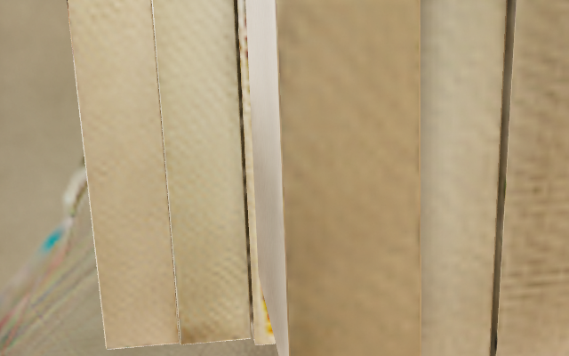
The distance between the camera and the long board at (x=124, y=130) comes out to 0.23 meters.
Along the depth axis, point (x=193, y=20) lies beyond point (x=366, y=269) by 0.09 meters.
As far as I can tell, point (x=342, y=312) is 0.13 meters from the camera.
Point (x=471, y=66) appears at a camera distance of 0.15 meters.
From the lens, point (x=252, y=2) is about 0.17 meters away.
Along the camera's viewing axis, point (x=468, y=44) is 0.15 meters out.
